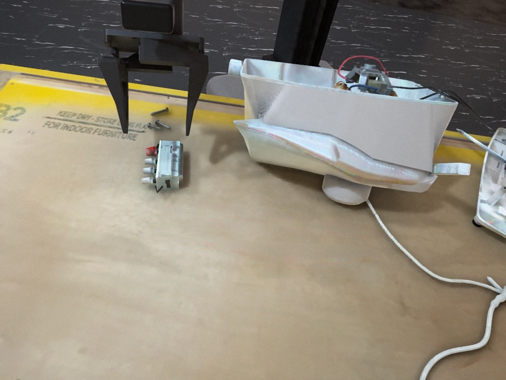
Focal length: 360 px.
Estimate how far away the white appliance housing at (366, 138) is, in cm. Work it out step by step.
Physical size: about 21.6 cm
Opposite edges: (241, 133), (439, 142)
Size in pixels = sqrt((439 - 241)^2 + (142 - 133)^2) = 198 px
Distance = focal length * physical size / size in pixels = 360 * 21.6 / 198 = 39.3 cm
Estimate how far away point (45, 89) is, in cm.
52.2
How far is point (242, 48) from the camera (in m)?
1.617
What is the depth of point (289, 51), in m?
1.010
